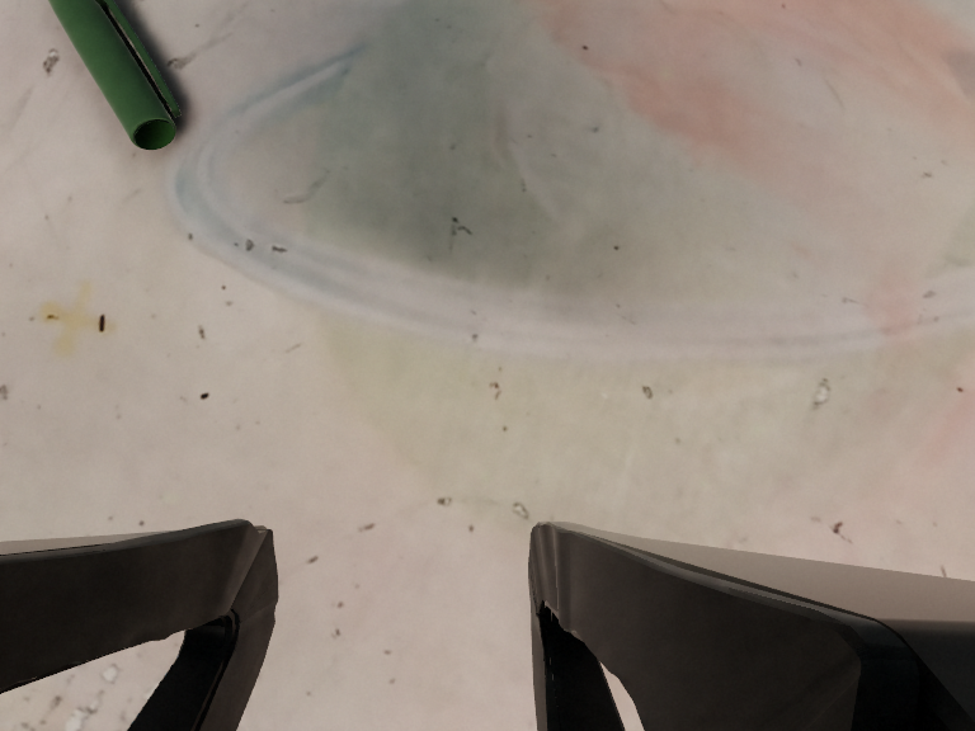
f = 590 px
(1) Quick one: in the hand's frame, is the green pen cap at (142, 105) up or down from the tool line, and how far? Round it.
Solution: Up: 9 centimeters
(2) Quick one: in the hand's frame, is the spot at (10, 232) up or down from the tool line, and how far? Round it.
Solution: Up: 6 centimeters
(3) Quick one: in the hand's frame, is the spot at (844, 309) up or down from the tool line, and how far? Round it.
Solution: Up: 3 centimeters
(4) Quick one: in the hand's frame, is the spot at (466, 135) up or down from the tool line, and how far? Round it.
Solution: Up: 9 centimeters
(5) How much do the fingers need to go left or right to get in line with the green pen cap at (142, 105)? Round it.
Solution: Left: 9 centimeters
(6) The spot at (844, 309) left of the gripper? Reply YES or NO.
Solution: NO
